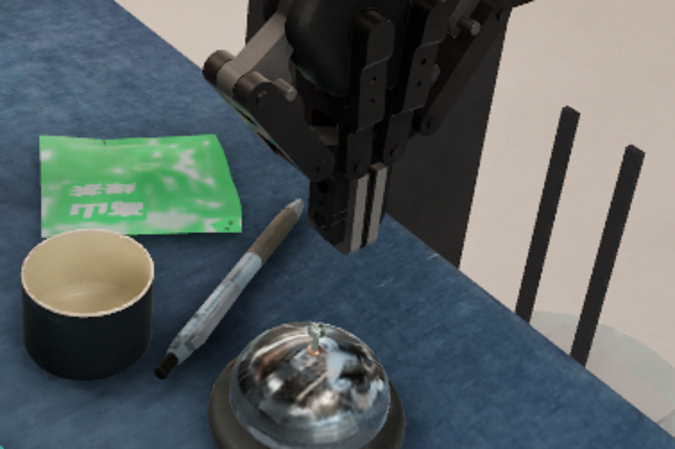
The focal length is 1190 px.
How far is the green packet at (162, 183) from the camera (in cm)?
62.9
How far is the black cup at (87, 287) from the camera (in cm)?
52.9
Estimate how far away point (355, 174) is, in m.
0.425
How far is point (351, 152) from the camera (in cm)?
41.8
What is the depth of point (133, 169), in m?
0.639
